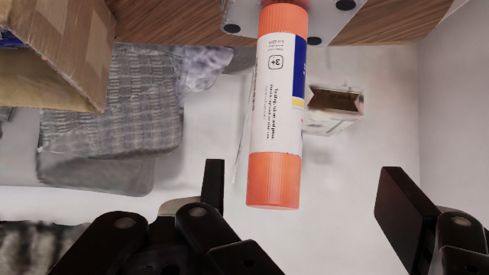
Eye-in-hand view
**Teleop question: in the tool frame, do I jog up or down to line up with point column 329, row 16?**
up

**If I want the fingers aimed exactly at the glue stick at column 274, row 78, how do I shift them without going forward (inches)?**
0.2 to the left and 1.0 up

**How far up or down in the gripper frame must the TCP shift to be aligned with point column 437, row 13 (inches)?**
1.4 up

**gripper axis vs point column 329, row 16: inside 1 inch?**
No.

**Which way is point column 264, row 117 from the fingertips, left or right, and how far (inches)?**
0.4 to the left

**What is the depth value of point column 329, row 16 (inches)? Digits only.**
9.5

